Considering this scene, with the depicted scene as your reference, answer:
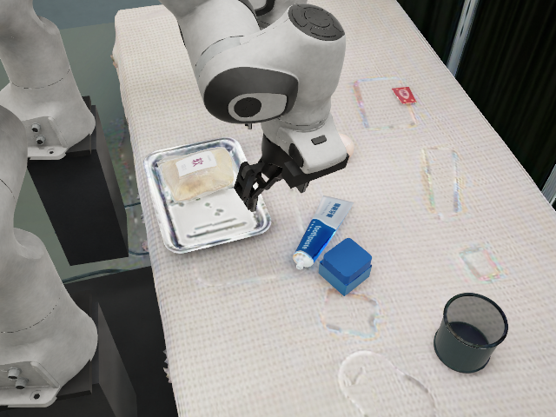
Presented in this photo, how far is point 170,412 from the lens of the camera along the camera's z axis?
1.39 meters

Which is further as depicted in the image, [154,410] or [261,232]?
[154,410]

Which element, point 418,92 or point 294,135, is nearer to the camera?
point 294,135

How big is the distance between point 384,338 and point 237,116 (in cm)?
42.8

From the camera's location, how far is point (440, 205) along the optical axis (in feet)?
3.55

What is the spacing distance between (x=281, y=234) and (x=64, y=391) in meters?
0.43

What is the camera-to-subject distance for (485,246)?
1.02 meters

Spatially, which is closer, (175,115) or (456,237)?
(456,237)

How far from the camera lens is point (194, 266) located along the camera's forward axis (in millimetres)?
988

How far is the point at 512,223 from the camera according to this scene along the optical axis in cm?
105.7

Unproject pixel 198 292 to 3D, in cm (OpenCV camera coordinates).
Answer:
(-12.9, 13.6, 95.4)

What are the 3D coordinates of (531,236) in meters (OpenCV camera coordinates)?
(0.445, 0.050, 1.038)

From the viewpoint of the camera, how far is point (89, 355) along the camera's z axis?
862mm

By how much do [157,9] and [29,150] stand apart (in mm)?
566

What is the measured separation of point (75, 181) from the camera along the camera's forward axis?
4.019ft

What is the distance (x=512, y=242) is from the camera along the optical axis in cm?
102.8

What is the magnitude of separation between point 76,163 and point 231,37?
2.067 ft
